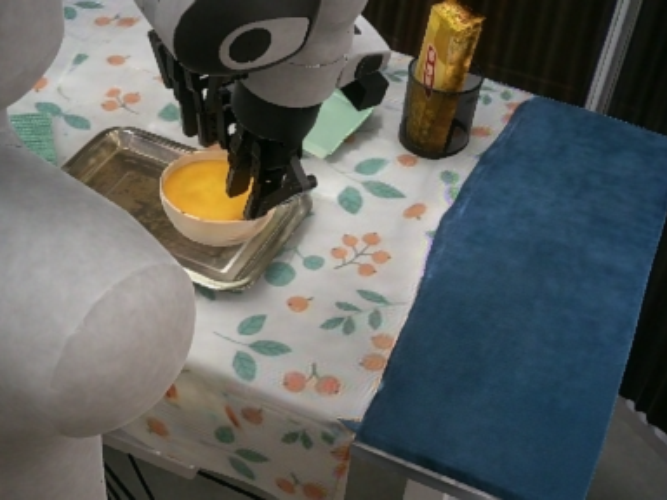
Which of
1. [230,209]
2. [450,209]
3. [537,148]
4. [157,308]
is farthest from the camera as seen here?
[537,148]

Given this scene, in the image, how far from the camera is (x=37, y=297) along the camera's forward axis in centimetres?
45.1

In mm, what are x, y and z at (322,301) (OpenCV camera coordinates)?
(-11, 49, 1014)

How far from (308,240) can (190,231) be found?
129 mm

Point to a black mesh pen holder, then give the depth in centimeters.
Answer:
(431, 111), 115.8 centimeters

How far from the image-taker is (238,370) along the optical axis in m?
0.937

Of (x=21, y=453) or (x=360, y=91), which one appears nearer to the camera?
(x=21, y=453)

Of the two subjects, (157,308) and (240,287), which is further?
(240,287)

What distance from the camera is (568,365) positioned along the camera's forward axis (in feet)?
3.227

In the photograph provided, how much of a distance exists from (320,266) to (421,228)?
117 millimetres

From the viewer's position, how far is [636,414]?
1733mm

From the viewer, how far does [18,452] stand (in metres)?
0.544

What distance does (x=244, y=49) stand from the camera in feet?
2.400

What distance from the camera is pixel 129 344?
1.505 ft

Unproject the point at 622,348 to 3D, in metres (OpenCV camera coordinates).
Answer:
(0.271, 0.092, 1.007)

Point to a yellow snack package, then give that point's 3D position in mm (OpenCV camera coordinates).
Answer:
(447, 23), at (118, -235, 1106)

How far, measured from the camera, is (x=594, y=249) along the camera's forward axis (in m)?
1.112

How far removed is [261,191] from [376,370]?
190 millimetres

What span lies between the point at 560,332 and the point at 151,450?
886 mm
